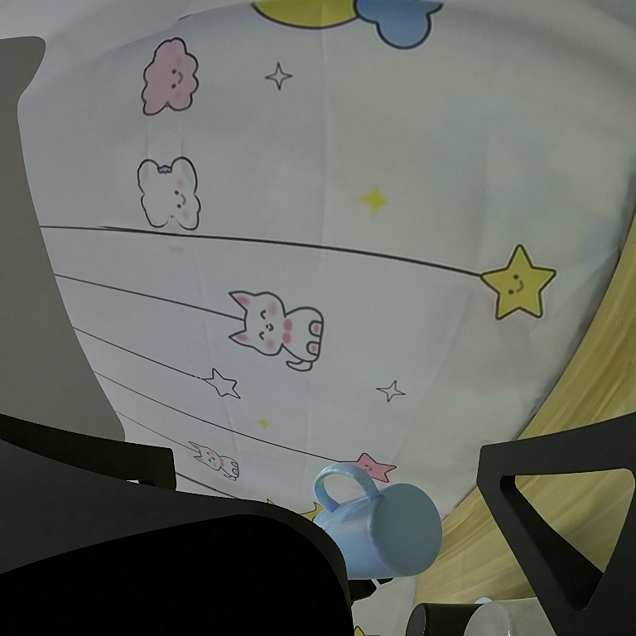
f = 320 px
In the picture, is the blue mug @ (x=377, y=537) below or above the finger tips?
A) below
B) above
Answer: A) below
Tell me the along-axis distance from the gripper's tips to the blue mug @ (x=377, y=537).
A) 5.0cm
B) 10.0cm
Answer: B) 10.0cm
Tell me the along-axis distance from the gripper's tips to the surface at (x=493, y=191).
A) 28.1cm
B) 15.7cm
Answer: B) 15.7cm
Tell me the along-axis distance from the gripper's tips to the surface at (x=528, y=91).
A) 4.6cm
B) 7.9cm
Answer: B) 7.9cm
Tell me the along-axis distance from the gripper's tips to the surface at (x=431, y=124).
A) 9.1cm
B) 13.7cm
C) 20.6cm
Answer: B) 13.7cm
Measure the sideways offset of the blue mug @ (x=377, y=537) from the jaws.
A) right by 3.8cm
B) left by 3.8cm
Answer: A) right by 3.8cm
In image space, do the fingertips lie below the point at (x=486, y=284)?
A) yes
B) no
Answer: A) yes
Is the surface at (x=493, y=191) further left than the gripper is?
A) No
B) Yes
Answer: A) No
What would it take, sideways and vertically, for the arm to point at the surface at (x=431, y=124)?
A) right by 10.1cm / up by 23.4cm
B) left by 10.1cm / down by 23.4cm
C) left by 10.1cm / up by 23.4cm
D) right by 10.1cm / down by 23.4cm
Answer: A) right by 10.1cm / up by 23.4cm
